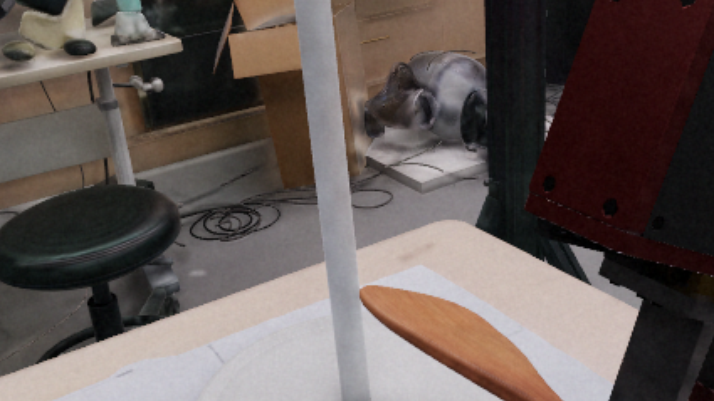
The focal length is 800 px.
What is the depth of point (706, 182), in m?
0.220
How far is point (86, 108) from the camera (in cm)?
204.7
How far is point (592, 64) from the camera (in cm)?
23.5
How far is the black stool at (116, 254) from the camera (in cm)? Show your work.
Real size ≈ 25.6 cm
Endpoints: (22, 288), (179, 232)
Size in the image = √((179 − 22)² + (288 − 232)²) = 167 px
Distance = focal length × real size ÷ size in the image = 800 × 25.6 ÷ 167 = 122.6 cm
